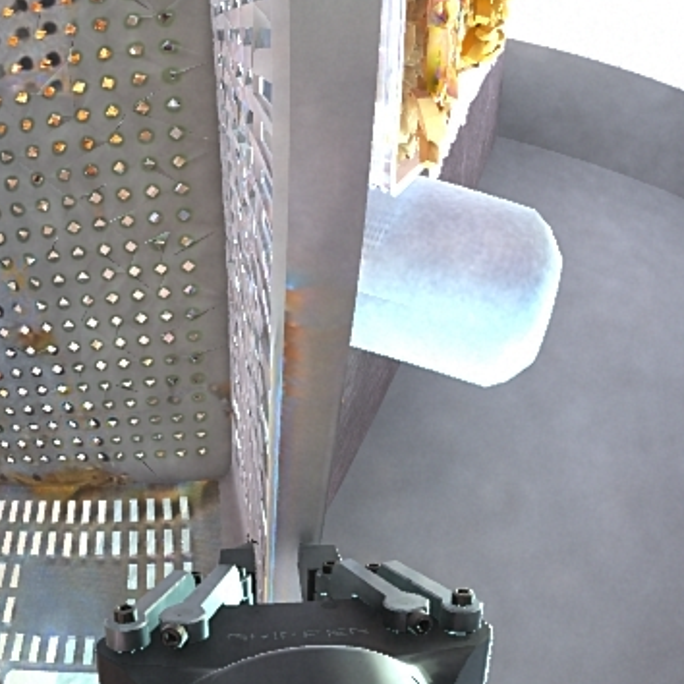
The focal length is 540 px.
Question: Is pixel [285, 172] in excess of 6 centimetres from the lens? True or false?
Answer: true

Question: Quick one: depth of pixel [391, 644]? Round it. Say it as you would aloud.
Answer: eleven centimetres

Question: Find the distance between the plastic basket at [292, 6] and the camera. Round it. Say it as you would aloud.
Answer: ten centimetres

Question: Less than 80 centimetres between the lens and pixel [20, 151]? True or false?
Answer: true

